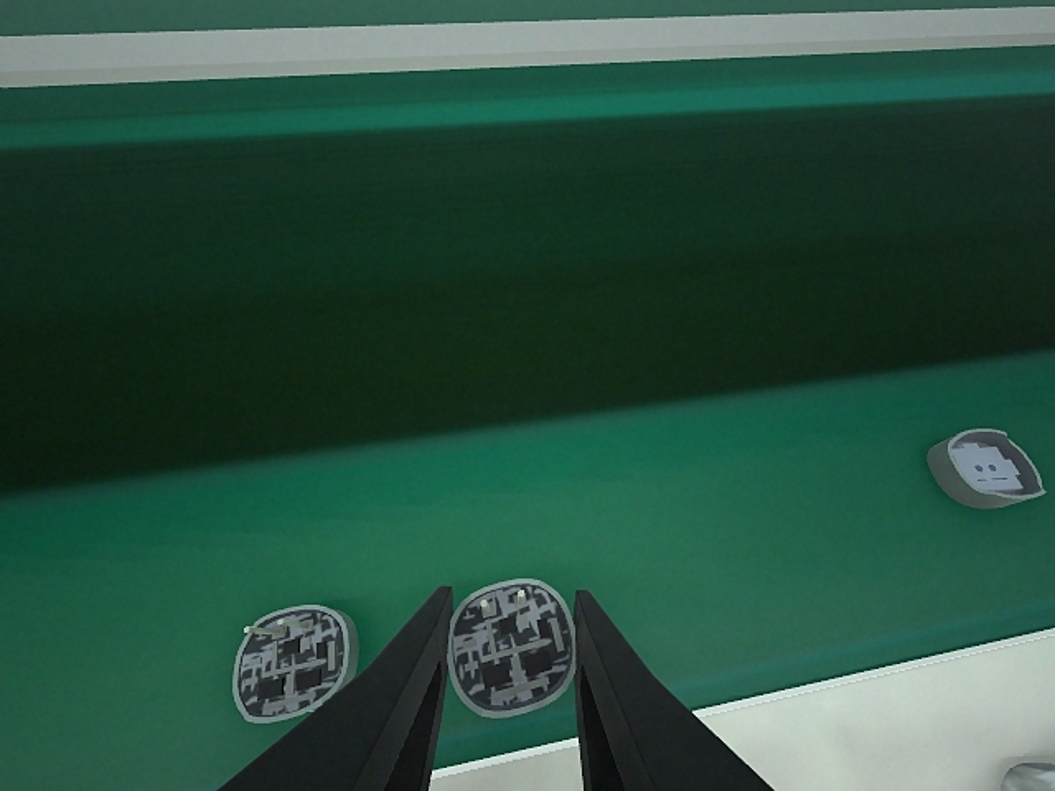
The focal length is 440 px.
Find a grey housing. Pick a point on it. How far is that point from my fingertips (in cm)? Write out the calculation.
Where the fingertips would meet: at (513, 609), depth: about 10.2 cm
Grey housing: at (490, 709), depth: about 9.0 cm
Forward = object depth - fingertip depth = 9.0 - 10.2 = -1.2 cm
Right of the fingertips: about -0.4 cm
Down from the fingertips: about 1.5 cm
Straight-line distance = sqrt(forward^2 + right^2 + down^2) = sqrt((-1.2)^2 + (-0.4)^2 + 1.5^2) = 2.0 cm
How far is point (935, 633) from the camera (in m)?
0.133
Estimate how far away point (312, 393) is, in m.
0.167
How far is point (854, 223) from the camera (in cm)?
23.1
